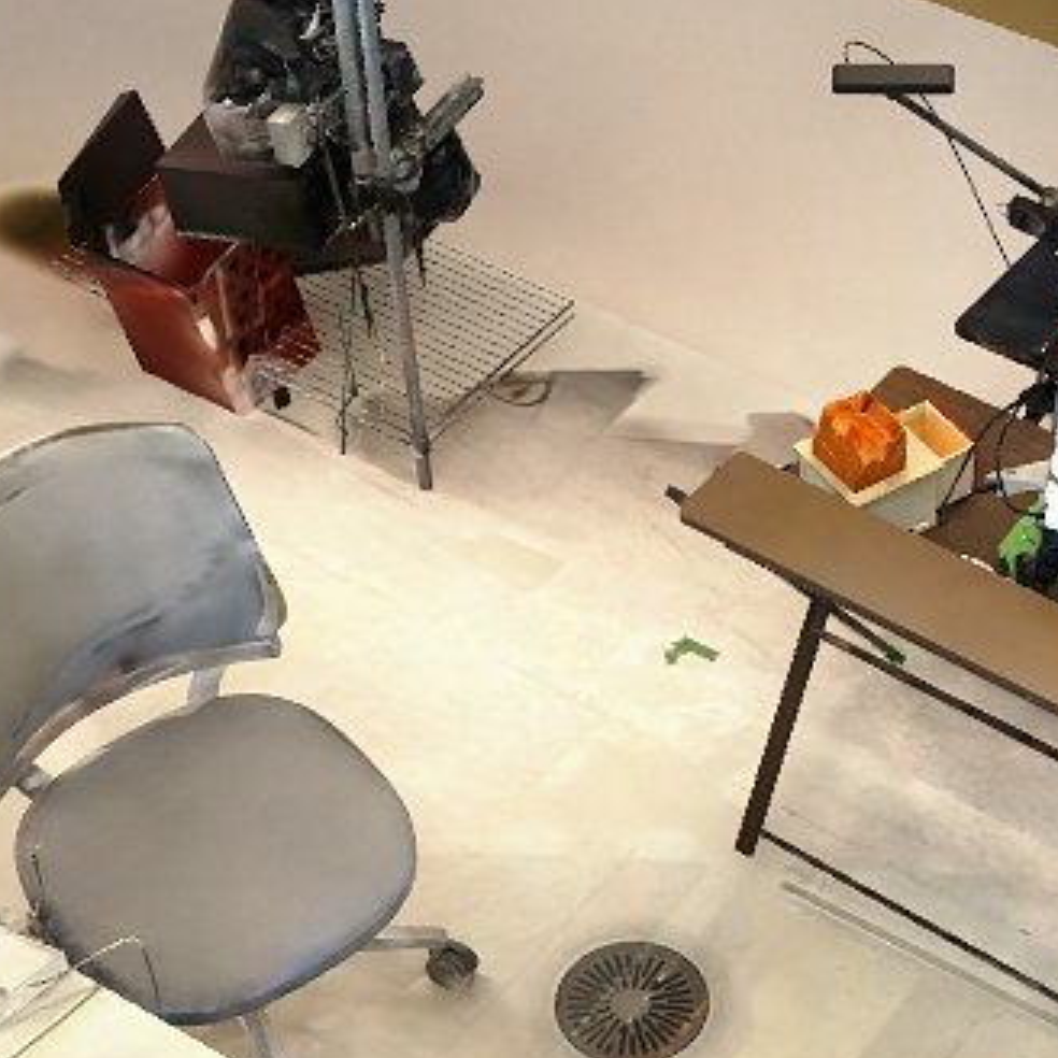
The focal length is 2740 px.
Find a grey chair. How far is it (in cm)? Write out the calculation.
Position in the image: (301, 814)
Opposite edges: (13, 856), (294, 703)
Size in pixels = √((294 - 13)² + (856 - 703)²) = 320 px
Actual size ≈ 44.0 cm
Depth = focal length · actual size / size in pixels = 2740 · 44.0 / 320 = 376.8 cm
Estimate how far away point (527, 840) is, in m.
4.313
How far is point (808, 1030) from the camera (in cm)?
403.8
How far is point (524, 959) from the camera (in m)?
4.145
